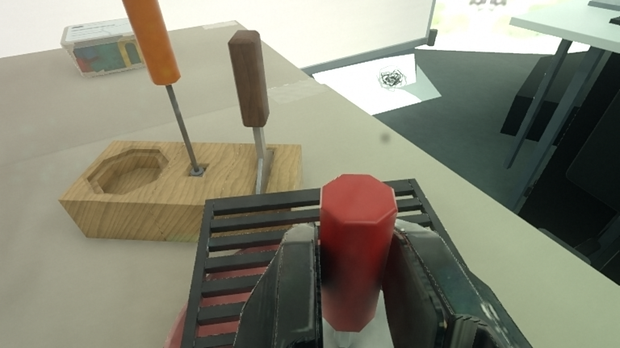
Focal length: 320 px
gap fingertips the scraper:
0.11 m
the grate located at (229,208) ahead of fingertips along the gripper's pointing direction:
0.07 m
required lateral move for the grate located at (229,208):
left
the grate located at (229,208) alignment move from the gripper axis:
left by 0.05 m / down by 0.03 m
